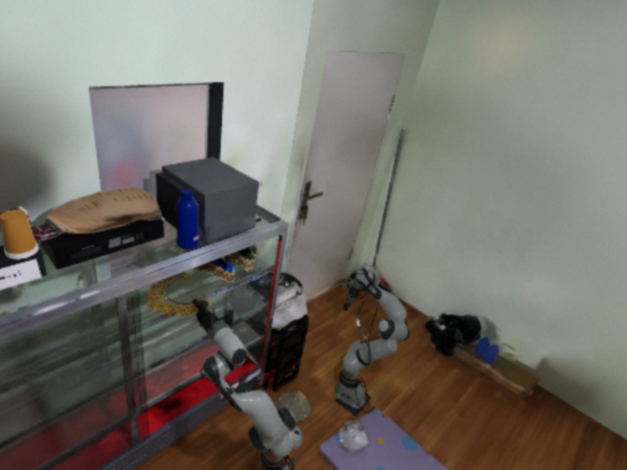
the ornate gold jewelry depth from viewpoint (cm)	164
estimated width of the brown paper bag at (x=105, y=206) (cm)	15
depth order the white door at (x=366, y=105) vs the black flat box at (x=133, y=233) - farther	white door
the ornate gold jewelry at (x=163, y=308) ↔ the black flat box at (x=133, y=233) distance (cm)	35
